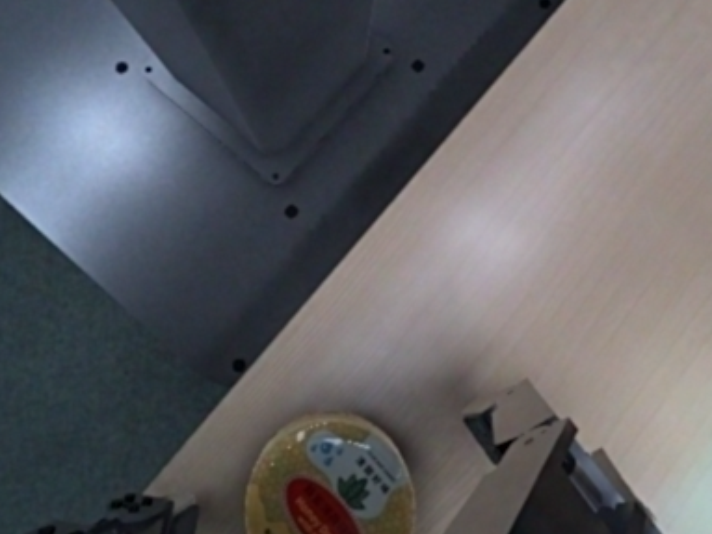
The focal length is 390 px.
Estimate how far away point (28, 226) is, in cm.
77.0
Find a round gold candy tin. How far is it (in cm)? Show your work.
Location: (350, 523)
Edge pixels: (245, 507), (414, 507)
Size in pixels = 414 - 245 = 169 px
Real size ≈ 7.1 cm
Depth = focal length · real size / size in pixels = 390 · 7.1 / 169 = 16.4 cm
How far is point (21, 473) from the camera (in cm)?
71.2
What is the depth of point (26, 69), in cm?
37.7
